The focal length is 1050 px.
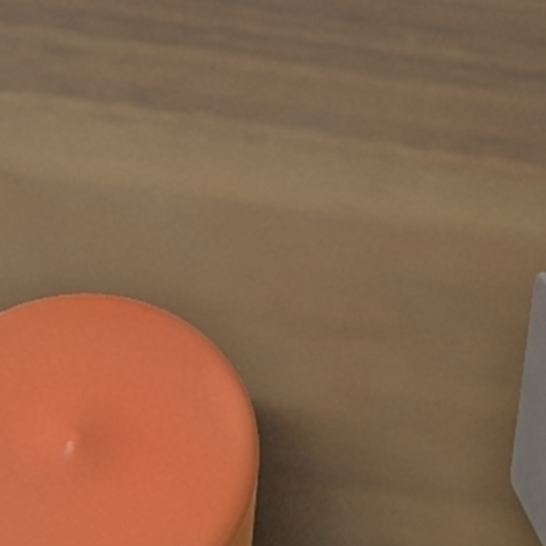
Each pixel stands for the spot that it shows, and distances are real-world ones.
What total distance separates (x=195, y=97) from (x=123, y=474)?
0.068 metres

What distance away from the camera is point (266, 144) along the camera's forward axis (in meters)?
0.127

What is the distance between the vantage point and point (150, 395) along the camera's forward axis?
0.077 metres

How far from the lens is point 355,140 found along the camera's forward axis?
5.04 inches

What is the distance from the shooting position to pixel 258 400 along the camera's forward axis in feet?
0.347

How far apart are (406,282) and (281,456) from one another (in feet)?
0.084

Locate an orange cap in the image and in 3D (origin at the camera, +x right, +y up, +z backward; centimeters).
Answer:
(107,427), at (-1.2, -1.1, -7.5)

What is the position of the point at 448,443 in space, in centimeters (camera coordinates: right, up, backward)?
(1.7, -1.7, -10.4)

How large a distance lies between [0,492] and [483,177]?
0.244 ft

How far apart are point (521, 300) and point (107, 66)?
59 millimetres

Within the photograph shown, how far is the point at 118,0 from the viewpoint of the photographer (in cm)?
14.1

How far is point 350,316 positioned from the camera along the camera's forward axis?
11.3 cm

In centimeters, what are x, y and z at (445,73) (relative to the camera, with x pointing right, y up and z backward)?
(2.2, 2.6, -13.6)

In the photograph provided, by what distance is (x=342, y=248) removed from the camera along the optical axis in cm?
11.8

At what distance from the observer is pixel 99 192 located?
121 mm
